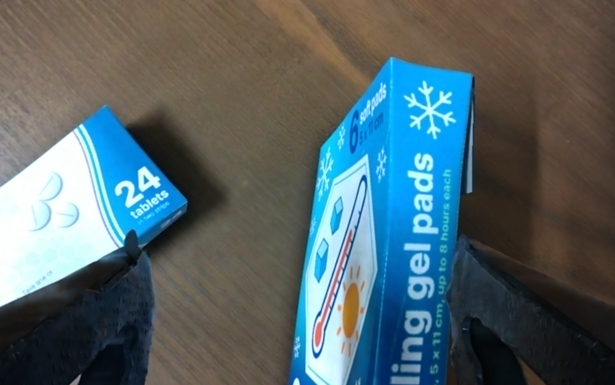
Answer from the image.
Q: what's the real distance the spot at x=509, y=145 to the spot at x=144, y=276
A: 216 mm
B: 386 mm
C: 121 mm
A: A
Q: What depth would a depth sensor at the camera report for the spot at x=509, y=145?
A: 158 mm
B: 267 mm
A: B
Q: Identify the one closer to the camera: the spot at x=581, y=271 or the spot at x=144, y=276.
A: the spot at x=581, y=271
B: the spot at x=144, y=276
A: B
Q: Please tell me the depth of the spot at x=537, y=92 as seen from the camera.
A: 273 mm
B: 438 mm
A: A
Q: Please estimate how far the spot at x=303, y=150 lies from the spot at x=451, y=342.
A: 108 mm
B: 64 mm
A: A
